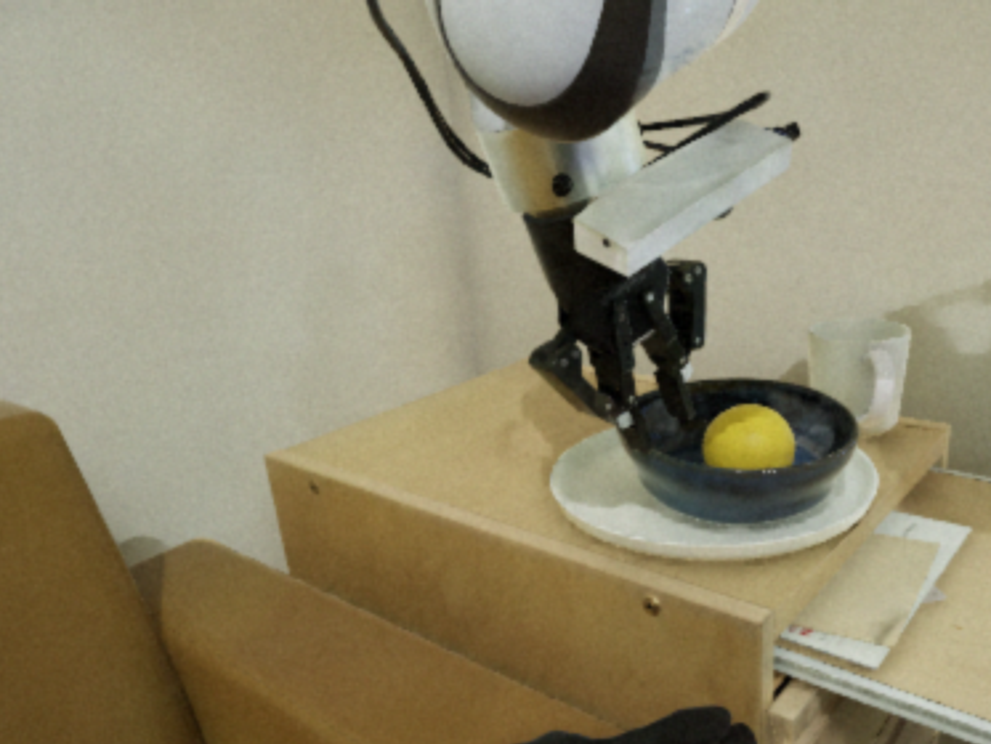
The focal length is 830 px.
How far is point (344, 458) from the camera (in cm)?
80.7
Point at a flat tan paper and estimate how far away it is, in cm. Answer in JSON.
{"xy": [894, 580], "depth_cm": 59.5}
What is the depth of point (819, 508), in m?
0.634
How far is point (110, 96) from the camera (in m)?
0.835
